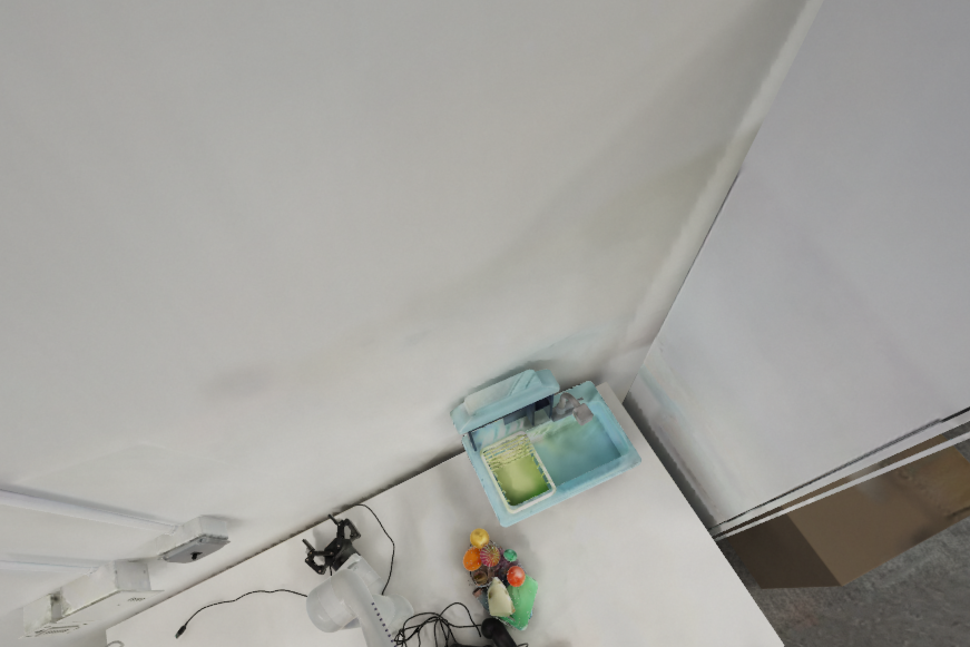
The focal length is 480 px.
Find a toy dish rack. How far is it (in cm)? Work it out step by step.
Location: (522, 469)
Endpoints: (502, 439), (534, 504)
Apparent size = √((534 - 502)² + (504 - 439)²) = 72 px
True size ≈ 18.5 cm
Distance from the camera = focal length × true size / apparent size = 480 × 18.5 / 72 = 123.3 cm
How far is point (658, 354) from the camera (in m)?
1.231
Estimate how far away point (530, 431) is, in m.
1.294
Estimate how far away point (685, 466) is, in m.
1.329
